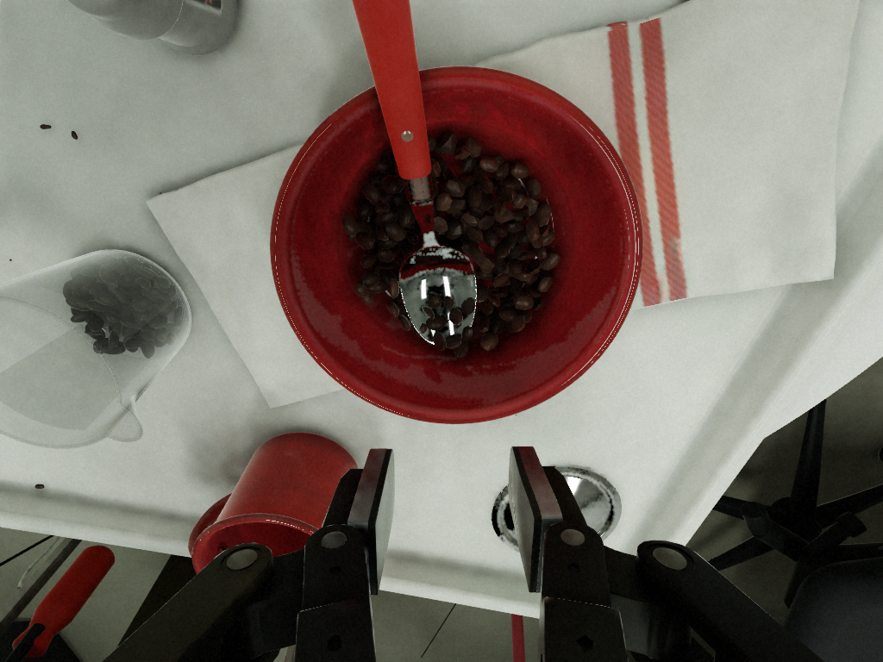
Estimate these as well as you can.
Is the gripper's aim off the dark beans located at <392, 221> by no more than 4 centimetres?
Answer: No
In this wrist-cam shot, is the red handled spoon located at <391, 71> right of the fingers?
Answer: No
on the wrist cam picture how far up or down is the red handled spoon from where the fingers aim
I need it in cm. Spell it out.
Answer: Up: twelve centimetres
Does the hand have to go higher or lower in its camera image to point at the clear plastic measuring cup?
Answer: Up
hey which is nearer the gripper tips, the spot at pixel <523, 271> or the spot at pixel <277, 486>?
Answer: The spot at pixel <523, 271>
